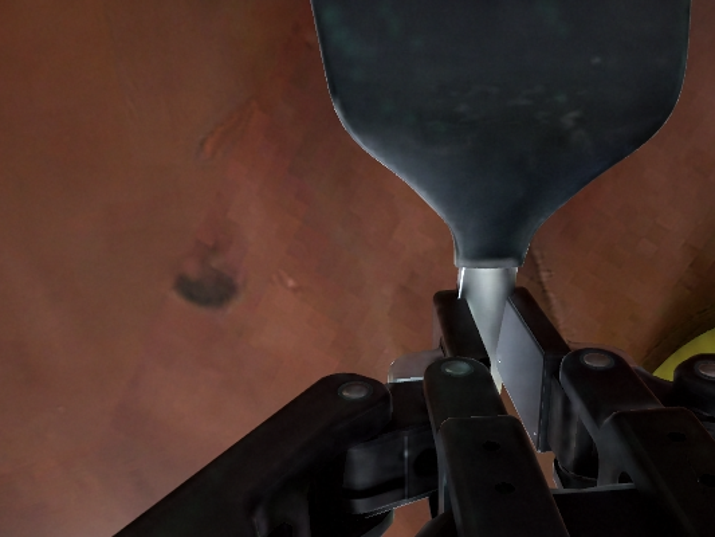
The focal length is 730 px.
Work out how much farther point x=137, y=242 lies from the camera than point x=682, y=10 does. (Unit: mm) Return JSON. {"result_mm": 90}
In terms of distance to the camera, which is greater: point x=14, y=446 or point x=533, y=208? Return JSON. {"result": "point x=14, y=446"}
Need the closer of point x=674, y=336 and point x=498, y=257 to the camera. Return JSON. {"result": "point x=498, y=257"}
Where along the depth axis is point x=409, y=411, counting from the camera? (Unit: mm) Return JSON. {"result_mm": 125}
